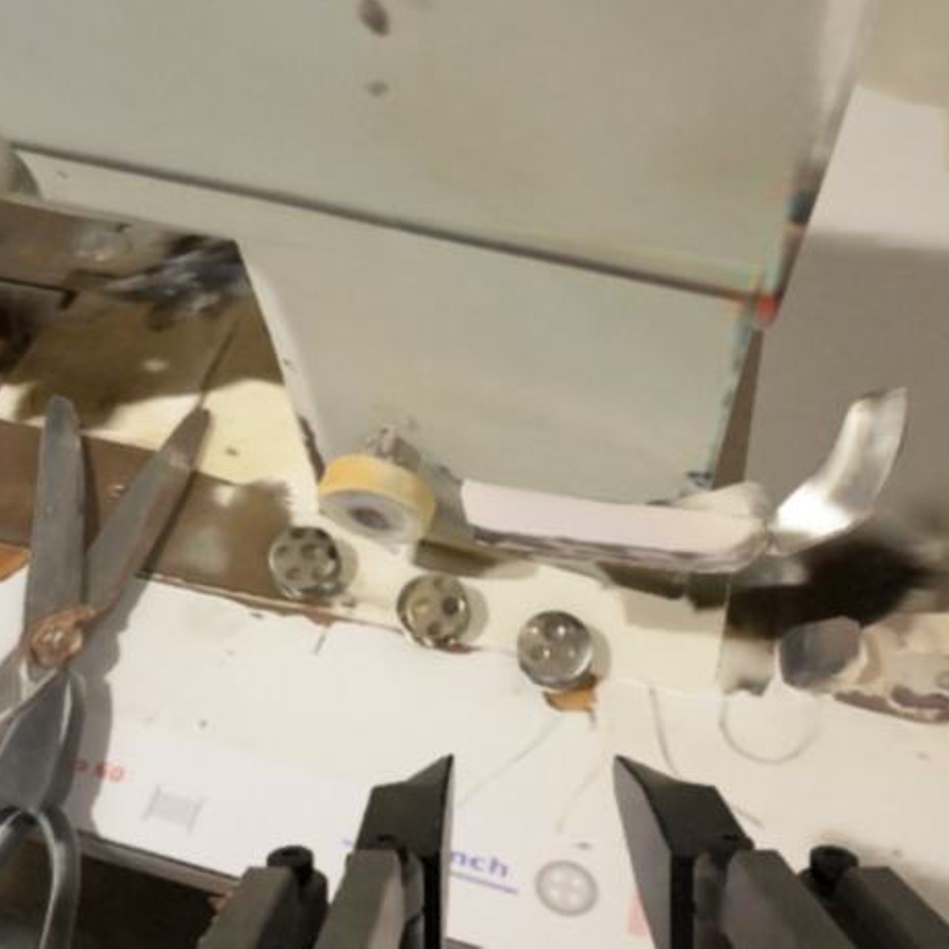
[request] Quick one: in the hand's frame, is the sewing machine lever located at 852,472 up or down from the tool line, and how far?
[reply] up: 0.060 m
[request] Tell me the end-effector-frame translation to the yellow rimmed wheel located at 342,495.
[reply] left: 0.053 m; up: 0.051 m; forward: 0.086 m
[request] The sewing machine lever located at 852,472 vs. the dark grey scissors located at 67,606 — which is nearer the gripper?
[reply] sewing machine lever
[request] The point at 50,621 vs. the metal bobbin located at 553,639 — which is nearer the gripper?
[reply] metal bobbin located at 553,639
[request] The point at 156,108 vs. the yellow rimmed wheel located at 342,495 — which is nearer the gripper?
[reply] yellow rimmed wheel located at 342,495
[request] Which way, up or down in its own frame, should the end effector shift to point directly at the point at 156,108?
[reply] up
